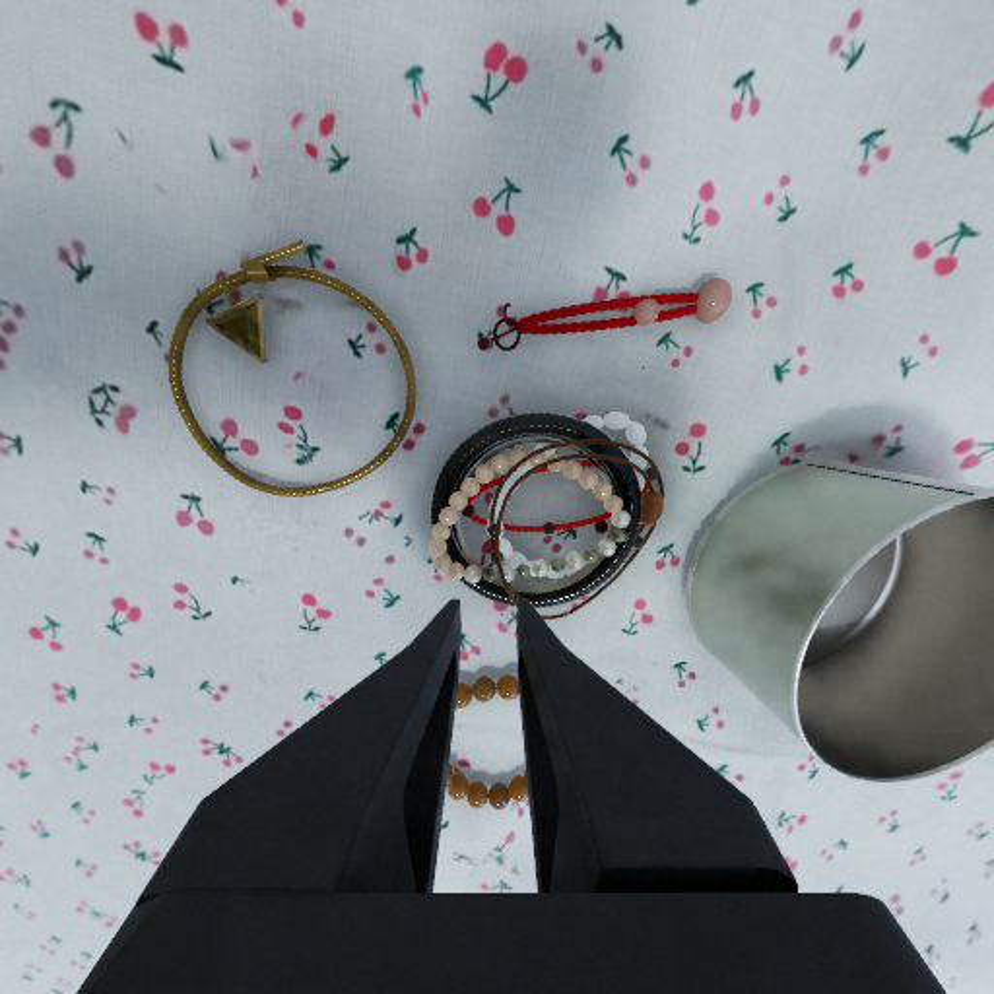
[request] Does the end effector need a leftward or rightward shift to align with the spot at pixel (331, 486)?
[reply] Left.
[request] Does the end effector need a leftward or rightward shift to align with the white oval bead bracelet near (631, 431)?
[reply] Right.
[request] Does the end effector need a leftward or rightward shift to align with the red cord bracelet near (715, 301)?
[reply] Right.
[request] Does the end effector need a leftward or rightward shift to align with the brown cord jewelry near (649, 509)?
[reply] Right.
